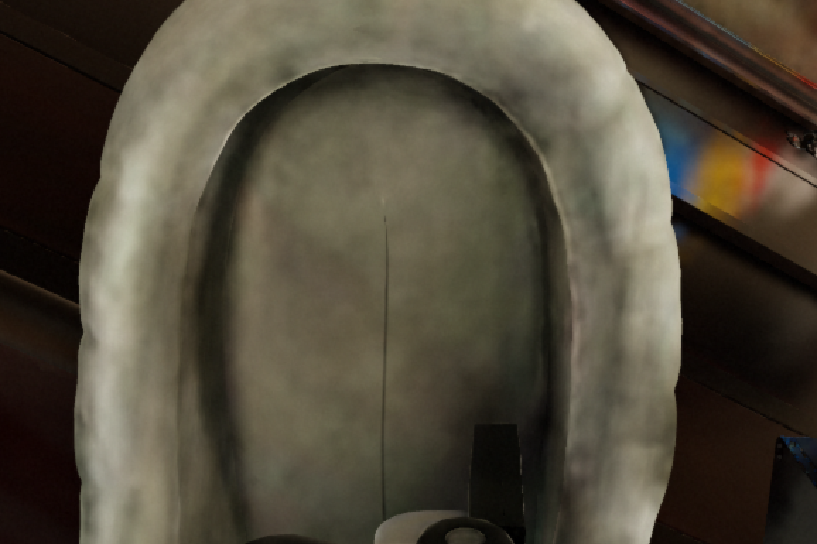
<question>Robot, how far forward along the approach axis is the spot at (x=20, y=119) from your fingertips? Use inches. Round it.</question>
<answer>Ignoring sideways offset, the spot at (x=20, y=119) is ahead of the fingertips along the gripper's axis by 5 in.</answer>
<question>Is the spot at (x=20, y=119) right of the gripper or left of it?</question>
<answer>Measured against the claw, the spot at (x=20, y=119) lies left.</answer>
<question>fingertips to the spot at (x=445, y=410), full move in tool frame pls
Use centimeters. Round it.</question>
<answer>The TCP reaches the spot at (x=445, y=410) after a tool-frame translation of 3 cm to the left, 1 cm up and 1 cm forward.</answer>
